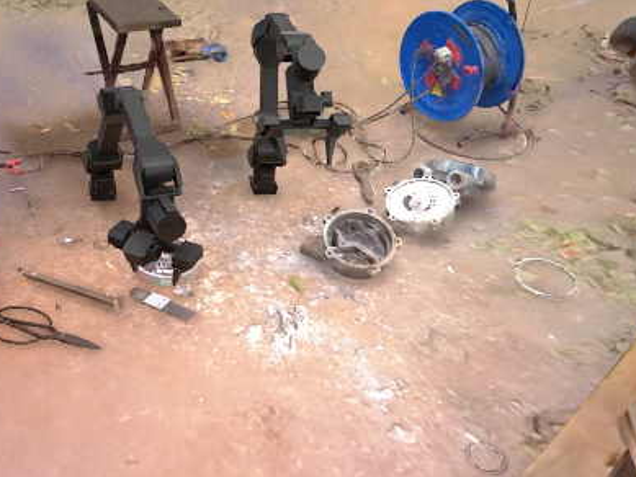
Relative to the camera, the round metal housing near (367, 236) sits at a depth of 1.89 m.
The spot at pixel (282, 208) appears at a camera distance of 2.01 m.
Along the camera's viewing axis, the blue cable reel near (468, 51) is 2.23 m out.
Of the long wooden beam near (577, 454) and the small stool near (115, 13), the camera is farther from the small stool.
